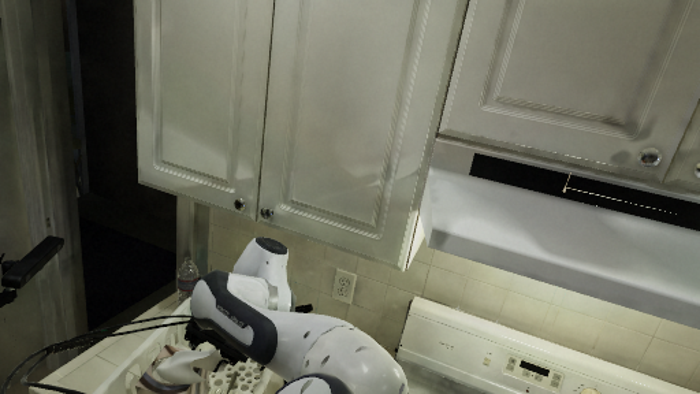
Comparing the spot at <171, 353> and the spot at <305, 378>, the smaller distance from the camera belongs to the spot at <305, 378>.
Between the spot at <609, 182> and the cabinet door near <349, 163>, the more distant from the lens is the cabinet door near <349, 163>.
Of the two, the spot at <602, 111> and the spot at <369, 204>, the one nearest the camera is the spot at <602, 111>.
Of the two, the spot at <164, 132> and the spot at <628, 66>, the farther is the spot at <164, 132>.
